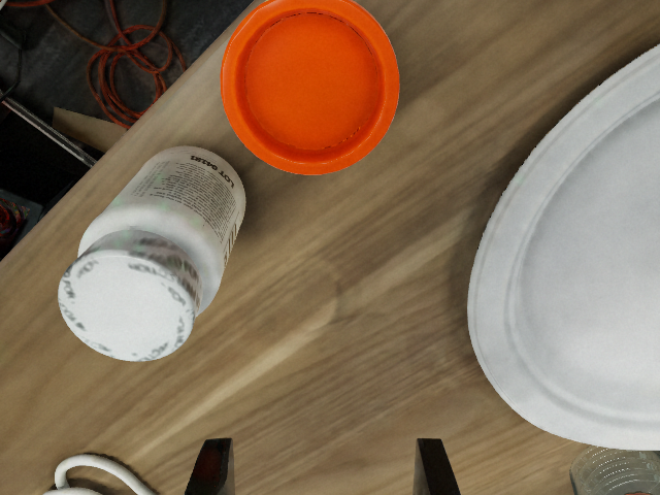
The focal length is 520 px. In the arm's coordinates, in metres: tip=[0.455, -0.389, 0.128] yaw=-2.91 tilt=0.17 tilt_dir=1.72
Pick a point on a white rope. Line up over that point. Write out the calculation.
White rope: at (62, 468)
Spot straight below the gripper: (329, 254)
Gap right in the picture ≈ -0.159 m
Gap up in the picture ≈ -0.147 m
Picture right, in the arm's axes = (cos(yaw), sin(yaw)) = (cos(-2.91), sin(-2.91)) = (-0.973, -0.230)
Picture up, in the arm's axes = (-sin(yaw), cos(yaw)) = (0.230, -0.973)
Move = gap right × picture right + gap up × picture up = -0.159 × (-0.973, -0.230) + (-0.147) × (0.230, -0.973) = (0.121, 0.180) m
New position = tip + move = (0.455, -0.389) + (0.121, 0.180) = (0.576, -0.209) m
Length of the move = √(0.121² + 0.180²) = 0.217 m
Lined up already (within 0.02 m)? 0.217 ≥ 0.02, so no
